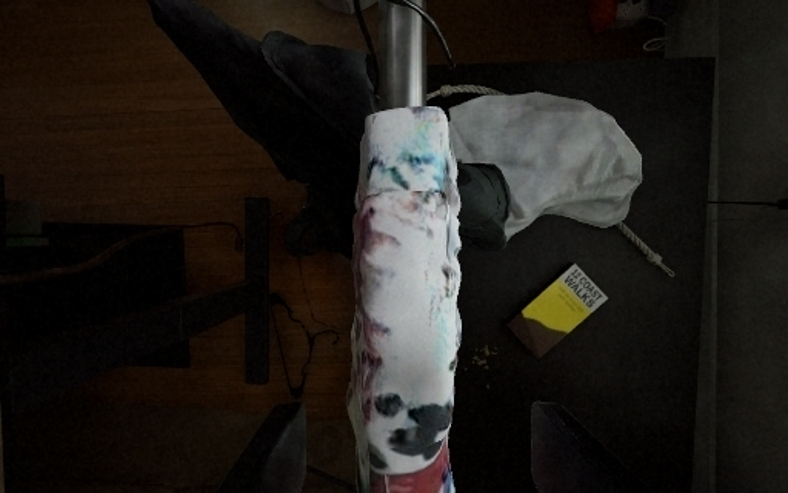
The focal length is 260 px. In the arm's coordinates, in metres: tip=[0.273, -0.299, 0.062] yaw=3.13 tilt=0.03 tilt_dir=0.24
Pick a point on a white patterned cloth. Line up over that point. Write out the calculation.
White patterned cloth: at (408, 421)
Going straight down, the gripper lands at: (411, 369)
Error right in the image ≈ -0.001 m
Error up in the image ≈ -0.021 m
Image right, in the arm's axes = (cos(yaw), sin(yaw)) = (cos(3.13), sin(3.13)) = (-1.000, 0.012)
Image up, in the arm's axes = (-sin(yaw), cos(yaw)) = (-0.012, -1.000)
Move = error right * image right + error up * image up = -0.001 * (-1.000, 0.012) + (-0.021) * (-0.012, -1.000) = (0.001, 0.021) m
Target = tip + move = (0.273, -0.299) + (0.001, 0.021) = (0.274, -0.278) m
Length of the move = sqrt(0.001^2 + 0.021^2) = 0.021 m
Lined up before the move (within 0.02 m)? 0.021 >= 0.02, so no
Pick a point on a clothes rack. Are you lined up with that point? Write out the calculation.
Clothes rack: at (402, 77)
Going straight down, the gripper lands at: (411, 369)
Error right in the image ≈ -0.003 m
Error up in the image ≈ 0.118 m
Image right, in the arm's axes = (cos(yaw), sin(yaw)) = (cos(3.13), sin(3.13)) = (-1.000, 0.012)
Image up, in the arm's axes = (-sin(yaw), cos(yaw)) = (-0.012, -1.000)
Move = error right * image right + error up * image up = -0.003 * (-1.000, 0.012) + 0.118 * (-0.012, -1.000) = (0.002, -0.118) m
Target = tip + move = (0.273, -0.299) + (0.002, -0.118) = (0.275, -0.417) m
Length of the move = sqrt(0.002^2 + (-0.118)^2) = 0.118 m
Lined up (within 0.02 m)? 0.118 >= 0.02, so no
